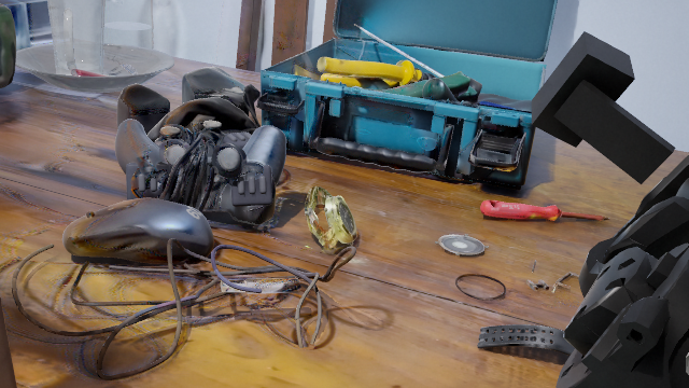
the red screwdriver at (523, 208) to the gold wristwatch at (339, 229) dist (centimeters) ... 21.0
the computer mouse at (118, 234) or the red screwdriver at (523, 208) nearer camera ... computer mouse
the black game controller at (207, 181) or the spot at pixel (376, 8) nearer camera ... black game controller at (207, 181)
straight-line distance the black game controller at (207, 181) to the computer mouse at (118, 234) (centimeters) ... 10.1
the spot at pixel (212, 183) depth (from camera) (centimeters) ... 62.3
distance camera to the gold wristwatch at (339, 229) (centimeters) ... 61.5
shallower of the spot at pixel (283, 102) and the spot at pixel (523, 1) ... spot at pixel (283, 102)
